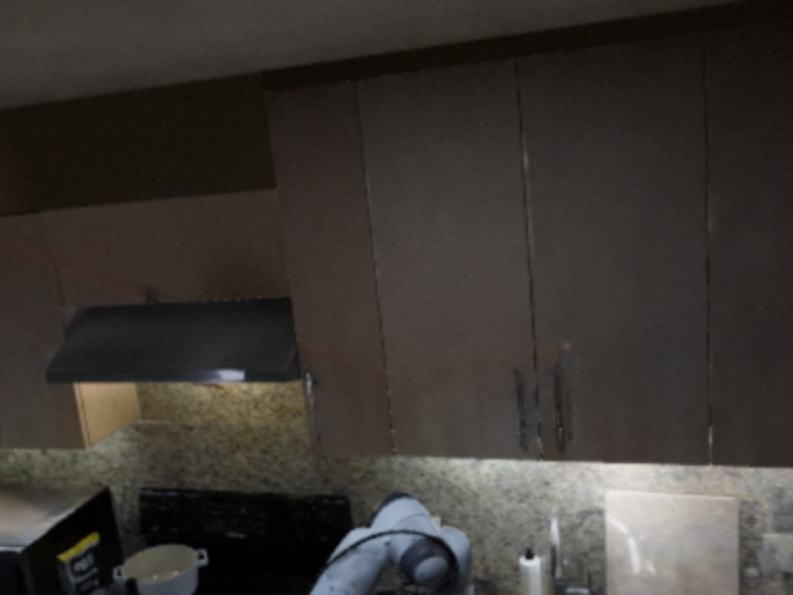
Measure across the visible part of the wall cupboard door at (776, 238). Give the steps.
Real span ≈ 98.9 cm
Edge pixels: (776, 20), (776, 467)
Span in pixels = 467 - 20 = 447 px
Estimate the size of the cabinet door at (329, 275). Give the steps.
Real span ≈ 99.2 cm
Edge pixels: (309, 87), (350, 456)
Span in pixels = √((350 - 309)² + (456 - 87)²) = 371 px
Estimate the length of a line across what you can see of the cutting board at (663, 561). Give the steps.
Real span ≈ 35.3 cm
Edge pixels: (605, 561), (738, 561)
Span in pixels = 738 - 605 = 133 px
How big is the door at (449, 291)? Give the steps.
Real span ≈ 99.2 cm
Edge pixels: (435, 69), (461, 458)
Span in pixels = √((461 - 435)² + (458 - 69)²) = 390 px
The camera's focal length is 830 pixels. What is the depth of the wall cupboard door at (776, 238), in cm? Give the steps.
Distance from the camera = focal length × real span / span in pixels = 830 × 98.9 / 447 = 183.6 cm
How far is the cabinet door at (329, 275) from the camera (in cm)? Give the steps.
Distance from the camera = focal length × real span / span in pixels = 830 × 99.2 / 371 = 221.9 cm
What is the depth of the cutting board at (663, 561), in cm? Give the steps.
Distance from the camera = focal length × real span / span in pixels = 830 × 35.3 / 133 = 220.3 cm
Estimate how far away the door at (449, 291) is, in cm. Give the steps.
Distance from the camera = focal length × real span / span in pixels = 830 × 99.2 / 390 = 211.1 cm
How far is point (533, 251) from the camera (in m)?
2.01
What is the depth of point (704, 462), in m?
2.00
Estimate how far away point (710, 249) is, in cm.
187.3
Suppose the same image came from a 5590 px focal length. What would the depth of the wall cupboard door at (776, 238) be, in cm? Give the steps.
Distance from the camera = focal length × real span / span in pixels = 5590 × 98.9 / 447 = 1236.8 cm
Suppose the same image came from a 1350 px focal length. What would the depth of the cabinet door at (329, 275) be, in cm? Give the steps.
Distance from the camera = focal length × real span / span in pixels = 1350 × 99.2 / 371 = 361.0 cm
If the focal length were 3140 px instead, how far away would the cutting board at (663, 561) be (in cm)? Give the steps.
Distance from the camera = focal length × real span / span in pixels = 3140 × 35.3 / 133 = 833.4 cm
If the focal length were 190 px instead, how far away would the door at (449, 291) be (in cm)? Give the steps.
Distance from the camera = focal length × real span / span in pixels = 190 × 99.2 / 390 = 48.3 cm
